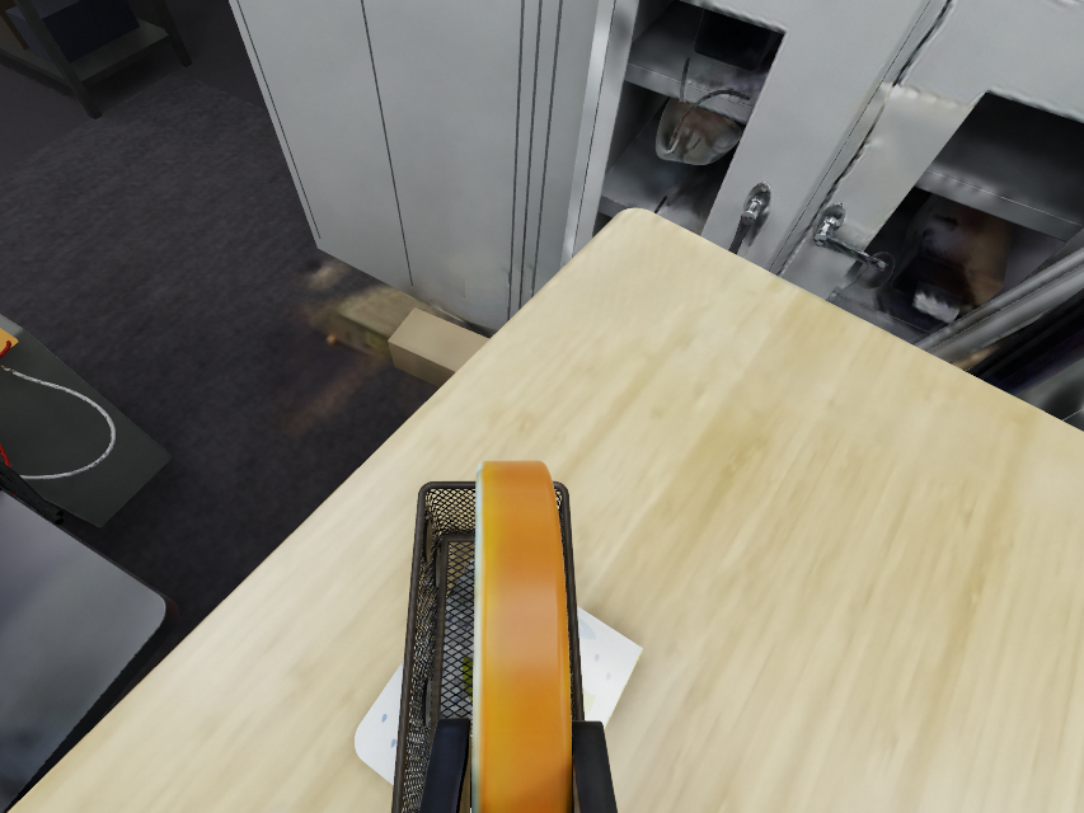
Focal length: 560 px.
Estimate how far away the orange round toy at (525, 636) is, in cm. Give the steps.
Physical size ≈ 2.0 cm
Endpoints: (474, 636), (568, 636)
Size in pixels = 568 − 474 = 94 px
Depth = focal length × physical size ÷ size in pixels = 560 × 2.0 ÷ 94 = 11.9 cm
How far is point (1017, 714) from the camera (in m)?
0.258
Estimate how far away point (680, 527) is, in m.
0.297
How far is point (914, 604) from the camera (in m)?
0.282
